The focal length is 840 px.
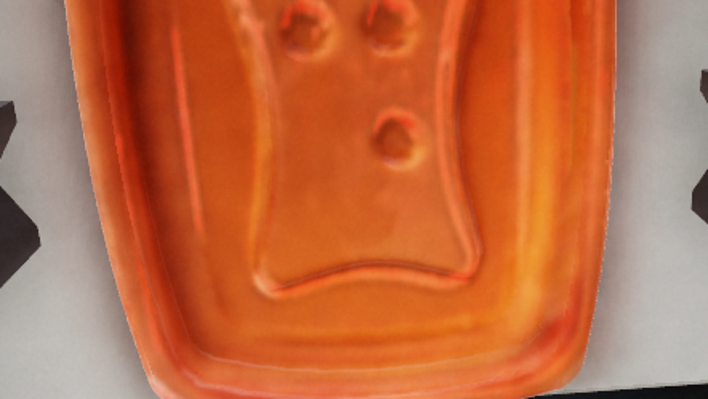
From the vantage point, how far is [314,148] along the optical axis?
0.14 meters

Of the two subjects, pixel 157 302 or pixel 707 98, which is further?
pixel 157 302

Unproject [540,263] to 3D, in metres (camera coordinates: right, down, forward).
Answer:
(0.033, 0.011, 0.146)

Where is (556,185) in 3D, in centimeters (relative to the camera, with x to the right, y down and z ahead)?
(3.5, -0.2, 14.1)

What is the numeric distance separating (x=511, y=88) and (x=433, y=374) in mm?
53

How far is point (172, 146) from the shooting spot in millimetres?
139

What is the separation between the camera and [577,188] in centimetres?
13.6

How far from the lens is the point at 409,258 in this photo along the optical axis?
144mm

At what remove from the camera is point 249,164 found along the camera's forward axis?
141 millimetres

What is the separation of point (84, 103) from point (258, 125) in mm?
27

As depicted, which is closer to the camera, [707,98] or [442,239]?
[707,98]

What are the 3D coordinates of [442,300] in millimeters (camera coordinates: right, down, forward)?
(16, 18, 149)

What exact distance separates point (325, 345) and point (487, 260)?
1.29 inches

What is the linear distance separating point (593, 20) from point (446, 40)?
0.02 meters

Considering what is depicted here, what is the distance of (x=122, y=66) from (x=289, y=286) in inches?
1.80

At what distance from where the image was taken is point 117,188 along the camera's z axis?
13.5 cm

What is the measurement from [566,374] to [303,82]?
6.8 centimetres

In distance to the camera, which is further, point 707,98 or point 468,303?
point 468,303

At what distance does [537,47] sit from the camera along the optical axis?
134 mm

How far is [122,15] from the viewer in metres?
0.13

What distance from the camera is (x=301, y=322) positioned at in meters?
0.15
